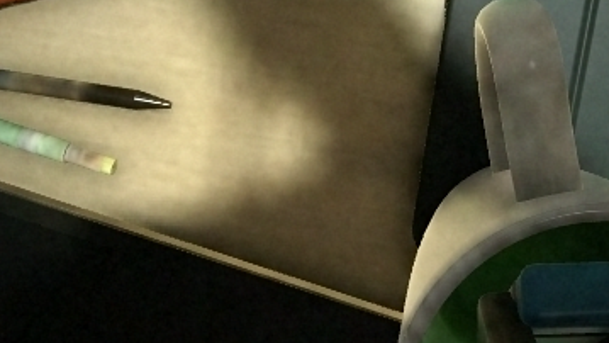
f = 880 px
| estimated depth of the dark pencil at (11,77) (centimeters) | 34.2 |
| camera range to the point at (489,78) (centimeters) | 24.1 |
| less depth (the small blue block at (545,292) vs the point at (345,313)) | small blue block at (545,292) |
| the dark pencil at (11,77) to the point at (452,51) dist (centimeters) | 16.4 |
